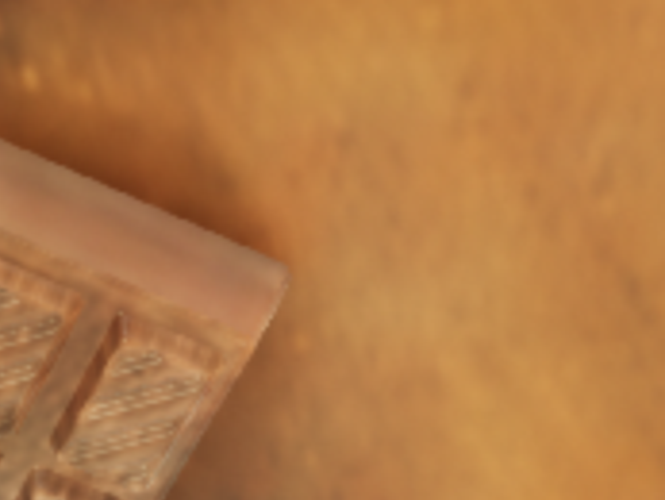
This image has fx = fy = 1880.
1. Find the distance between the chocolate bar at (36,271) and the camera.
[a] 50.3 cm [b] 28.5 cm [c] 16.1 cm
[c] 16.1 cm
2. How far does point (555,228) sit from the chocolate bar at (36,271)?
[a] 2.9 cm [b] 4.6 cm
[b] 4.6 cm
3. I need the actual distance from point (347,132) to point (55,205), not the on-screen one.
[a] 4.2 cm [b] 2.6 cm
[b] 2.6 cm
4. How far from point (436,290) is point (301,28)?
[a] 1.4 cm [b] 2.9 cm [c] 0.7 cm
[b] 2.9 cm
5. What's the range from the camera to point (436,290)?
[a] 17.4 cm [b] 6.1 cm [c] 29.5 cm [d] 10.3 cm
[a] 17.4 cm
6. What is the distance between point (144,355) and point (259,259), measured point to point?
1.5 cm
